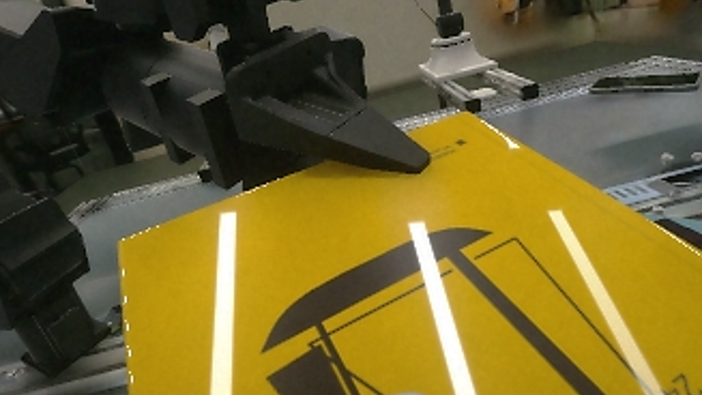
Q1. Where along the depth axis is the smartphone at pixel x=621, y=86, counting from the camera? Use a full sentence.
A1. The camera is separated from the smartphone at pixel x=621, y=86 by 722 mm.

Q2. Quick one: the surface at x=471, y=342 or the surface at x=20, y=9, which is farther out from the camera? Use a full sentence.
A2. In terms of distance to the camera, between the surface at x=20, y=9 and the surface at x=471, y=342 the larger belongs to the surface at x=20, y=9.

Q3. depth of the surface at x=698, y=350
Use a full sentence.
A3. The surface at x=698, y=350 has a depth from the camera of 99 mm.

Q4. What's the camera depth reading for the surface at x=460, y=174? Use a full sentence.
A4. Looking through the camera, the surface at x=460, y=174 is about 153 mm away.

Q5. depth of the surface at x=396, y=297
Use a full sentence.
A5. In camera coordinates, the surface at x=396, y=297 has a depth of 116 mm.

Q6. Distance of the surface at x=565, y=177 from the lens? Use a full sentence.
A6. The surface at x=565, y=177 has a depth from the camera of 148 mm.

